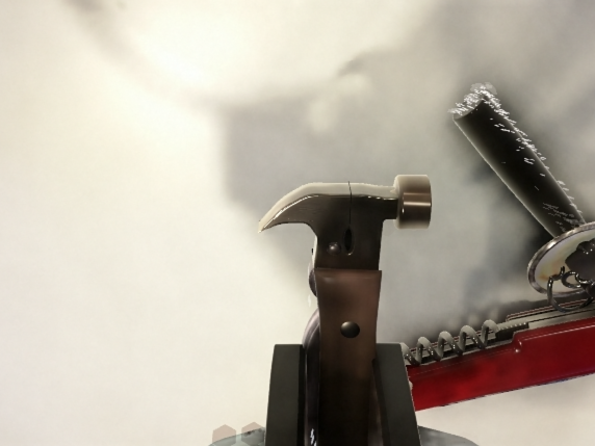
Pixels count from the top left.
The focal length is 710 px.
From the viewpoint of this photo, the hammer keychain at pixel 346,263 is fourteen centimetres away.
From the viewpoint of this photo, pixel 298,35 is nineteen centimetres away.
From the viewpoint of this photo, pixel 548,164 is twenty centimetres away.
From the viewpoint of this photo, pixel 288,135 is twenty centimetres away.
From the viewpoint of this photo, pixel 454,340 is twenty-one centimetres away.
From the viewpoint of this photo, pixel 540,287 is twenty-one centimetres away.
